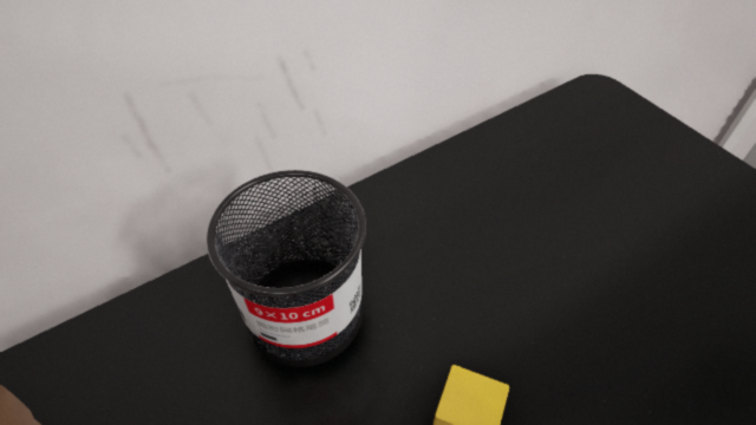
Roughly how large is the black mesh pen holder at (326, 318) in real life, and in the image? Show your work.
True size ≈ 12.6 cm
Opposite edges: (257, 177), (345, 348)
Size in pixels = √((345 - 257)² + (348 - 177)²) = 192 px
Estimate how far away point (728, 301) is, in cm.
38.7
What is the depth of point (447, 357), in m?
0.360
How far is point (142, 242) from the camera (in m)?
0.412
